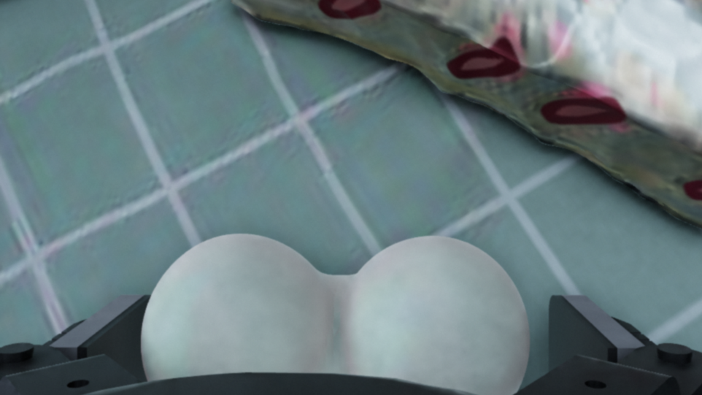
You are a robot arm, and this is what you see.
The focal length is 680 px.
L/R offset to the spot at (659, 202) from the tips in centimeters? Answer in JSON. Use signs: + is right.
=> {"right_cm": 7.7}
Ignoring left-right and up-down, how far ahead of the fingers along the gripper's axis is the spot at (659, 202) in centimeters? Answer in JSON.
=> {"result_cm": 1.8}
